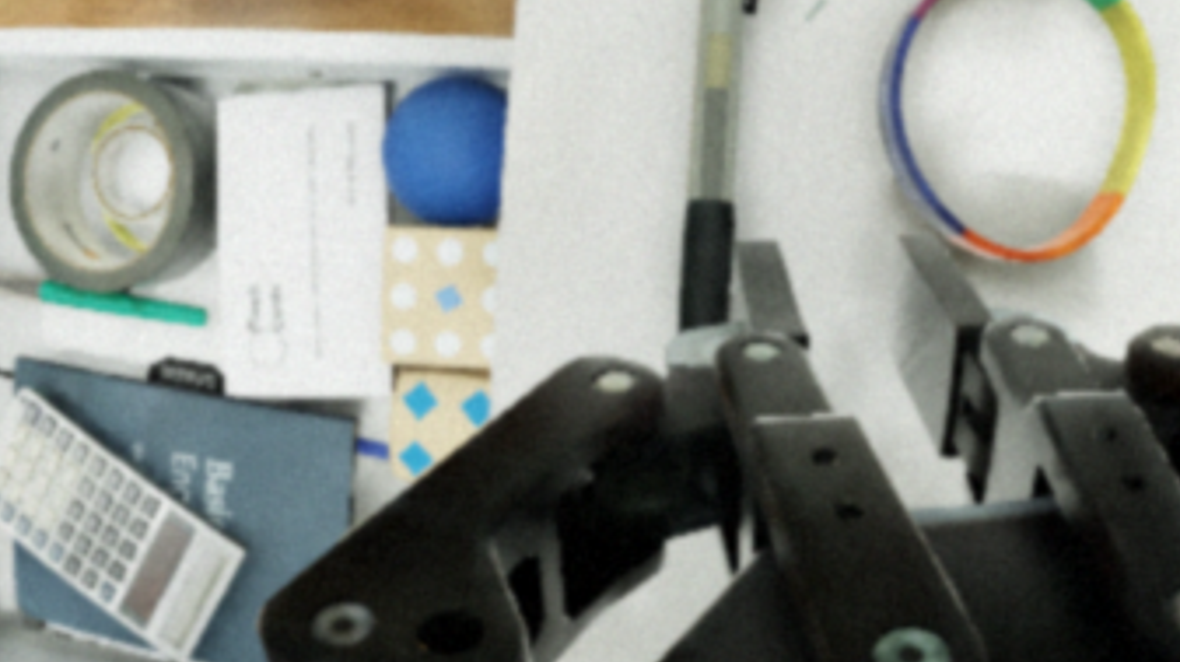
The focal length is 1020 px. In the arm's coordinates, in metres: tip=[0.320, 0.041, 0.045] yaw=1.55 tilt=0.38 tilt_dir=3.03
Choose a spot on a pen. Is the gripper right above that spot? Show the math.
Pen: pixel (723, 57)
Spot straight below the gripper: (787, 274)
Gap right in the picture ≈ -0.014 m
Gap up in the picture ≈ 0.045 m
Picture right, in the arm's axes = (cos(yaw), sin(yaw)) = (cos(1.55), sin(1.55)) = (0.021, 1.000)
Picture up, in the arm's axes = (-sin(yaw), cos(yaw)) = (-1.000, 0.021)
Move = gap right × picture right + gap up × picture up = -0.014 × (0.021, 1.000) + 0.045 × (-1.000, 0.021) = (-0.045, -0.013) m
New position = tip + move = (0.320, 0.041) + (-0.045, -0.013) = (0.275, 0.028) m
Length of the move = √((-0.045)² + (-0.013)²) = 0.047 m
Lined up (within 0.02 m)? 0.047 ≥ 0.02, so no
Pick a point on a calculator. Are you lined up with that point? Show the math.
Calculator: pixel (169, 551)
Spot straight below the gripper: (787, 274)
Gap right in the picture ≈ -0.242 m
Gap up in the picture ≈ -0.134 m
Picture right, in the arm's axes = (cos(yaw), sin(yaw)) = (cos(1.55), sin(1.55)) = (0.021, 1.000)
Picture up, in the arm's axes = (-sin(yaw), cos(yaw)) = (-1.000, 0.021)
Move = gap right × picture right + gap up × picture up = -0.242 × (0.021, 1.000) + (-0.134) × (-1.000, 0.021) = (0.129, -0.245) m
New position = tip + move = (0.320, 0.041) + (0.129, -0.245) = (0.449, -0.204) m
Length of the move = √(0.129² + (-0.245)²) = 0.277 m
Lined up (within 0.02 m)? 0.277 ≥ 0.02, so no
